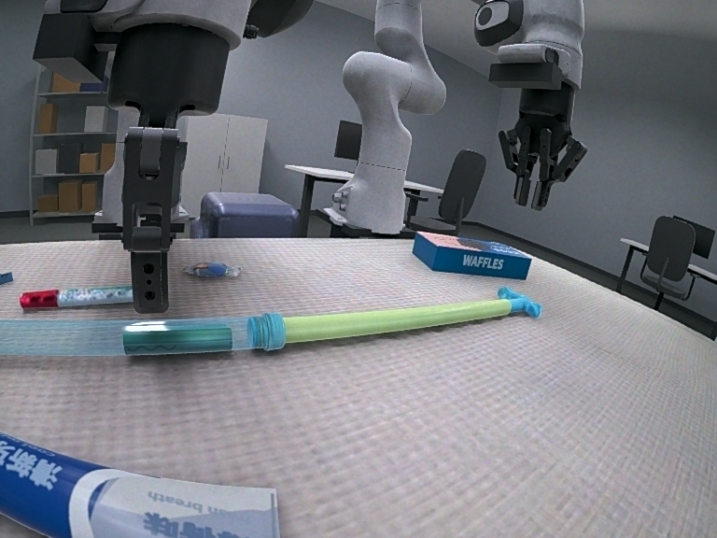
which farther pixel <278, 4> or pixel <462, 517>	pixel <278, 4>
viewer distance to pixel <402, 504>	5.8 inches
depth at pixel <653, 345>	15.4 inches
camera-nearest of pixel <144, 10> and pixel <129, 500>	pixel <129, 500>
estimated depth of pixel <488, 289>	20.4 inches
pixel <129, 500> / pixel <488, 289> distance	20.6 inches
